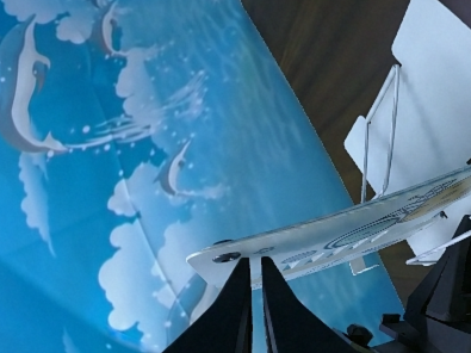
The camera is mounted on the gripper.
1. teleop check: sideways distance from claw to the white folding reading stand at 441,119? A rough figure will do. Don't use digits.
Right: fourteen centimetres.
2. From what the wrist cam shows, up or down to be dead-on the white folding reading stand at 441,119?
Up.
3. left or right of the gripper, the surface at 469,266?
Right.
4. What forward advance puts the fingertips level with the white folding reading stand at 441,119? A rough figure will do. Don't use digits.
Eleven centimetres.
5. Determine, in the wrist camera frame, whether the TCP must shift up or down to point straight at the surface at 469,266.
Down.
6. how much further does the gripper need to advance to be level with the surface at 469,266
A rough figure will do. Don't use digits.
Six centimetres.
